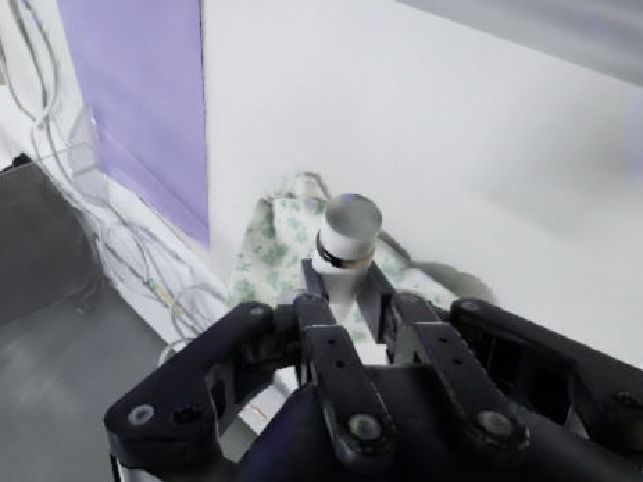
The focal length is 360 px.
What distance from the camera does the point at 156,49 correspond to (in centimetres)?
34.2

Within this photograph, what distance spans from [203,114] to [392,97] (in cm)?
19.8

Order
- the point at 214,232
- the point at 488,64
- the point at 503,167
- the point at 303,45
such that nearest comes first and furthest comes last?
the point at 488,64 < the point at 503,167 < the point at 303,45 < the point at 214,232

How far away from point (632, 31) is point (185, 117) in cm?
34.2

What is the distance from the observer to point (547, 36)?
0.19 metres

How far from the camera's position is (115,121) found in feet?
1.48

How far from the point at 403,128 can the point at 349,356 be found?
193 millimetres

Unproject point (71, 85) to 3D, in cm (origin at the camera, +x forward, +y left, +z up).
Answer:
(48.0, 36.0, 22.2)

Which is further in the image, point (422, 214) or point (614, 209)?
point (422, 214)

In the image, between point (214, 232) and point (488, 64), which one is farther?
point (214, 232)

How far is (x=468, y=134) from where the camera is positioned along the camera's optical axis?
0.744ft

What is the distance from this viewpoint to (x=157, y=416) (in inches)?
2.89

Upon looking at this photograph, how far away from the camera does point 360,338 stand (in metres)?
0.28

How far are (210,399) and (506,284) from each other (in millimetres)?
233

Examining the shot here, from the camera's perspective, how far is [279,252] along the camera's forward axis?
1.075 feet

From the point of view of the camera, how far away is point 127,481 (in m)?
0.07

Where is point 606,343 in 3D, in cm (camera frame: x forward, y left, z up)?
(24.3, -17.1, -6.3)
